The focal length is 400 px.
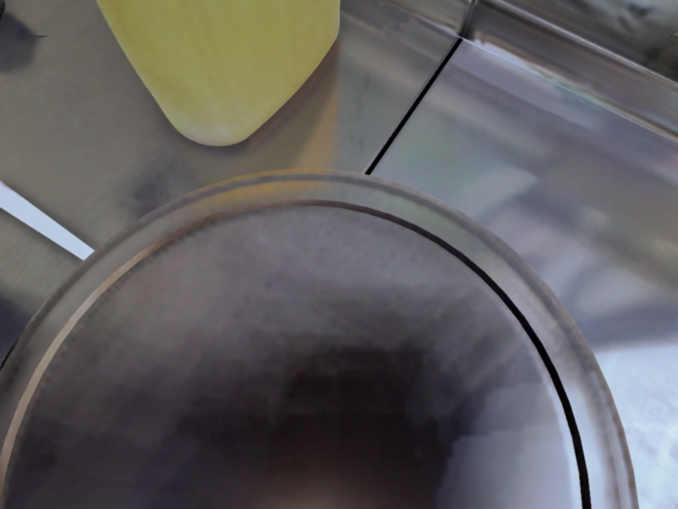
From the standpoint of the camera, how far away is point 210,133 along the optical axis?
0.249 metres

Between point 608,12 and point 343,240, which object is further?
point 608,12

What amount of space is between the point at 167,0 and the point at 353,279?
0.183m

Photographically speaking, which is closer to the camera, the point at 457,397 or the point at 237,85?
the point at 457,397

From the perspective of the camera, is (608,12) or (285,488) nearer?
(285,488)

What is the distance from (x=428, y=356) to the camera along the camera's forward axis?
0.035 meters

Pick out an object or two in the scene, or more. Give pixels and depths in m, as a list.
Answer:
- white fork (41,224): 0.238 m

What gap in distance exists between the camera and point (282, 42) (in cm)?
23.1

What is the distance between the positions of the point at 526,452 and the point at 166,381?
30 millimetres

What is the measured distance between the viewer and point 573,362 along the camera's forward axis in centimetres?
3.6

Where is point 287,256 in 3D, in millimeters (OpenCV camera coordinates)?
(-5, 0, 38)

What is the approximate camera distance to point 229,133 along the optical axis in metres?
0.251

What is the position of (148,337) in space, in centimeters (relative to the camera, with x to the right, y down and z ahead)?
(-1.7, 0.7, 3.5)

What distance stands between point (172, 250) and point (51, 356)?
13mm

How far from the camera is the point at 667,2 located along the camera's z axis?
0.225m

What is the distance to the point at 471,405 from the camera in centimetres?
3.3

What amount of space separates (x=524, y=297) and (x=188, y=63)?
0.680ft

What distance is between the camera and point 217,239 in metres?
0.039
